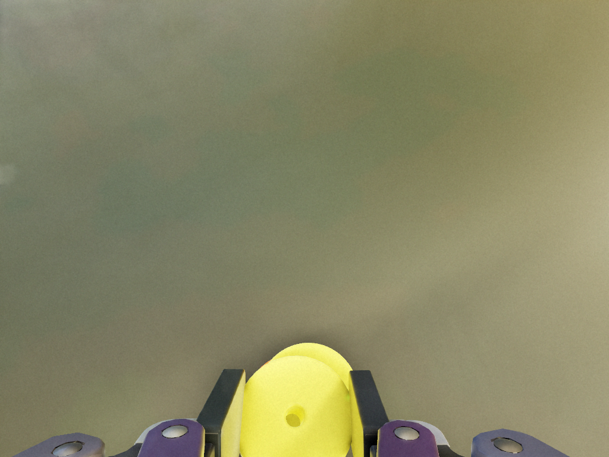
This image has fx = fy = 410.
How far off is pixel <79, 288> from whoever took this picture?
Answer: 203 millimeters
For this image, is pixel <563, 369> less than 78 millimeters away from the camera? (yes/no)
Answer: no
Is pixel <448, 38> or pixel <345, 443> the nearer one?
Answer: pixel <345, 443>
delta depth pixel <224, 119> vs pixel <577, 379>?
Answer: 81 millimeters
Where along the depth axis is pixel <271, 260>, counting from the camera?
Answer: 211 millimeters
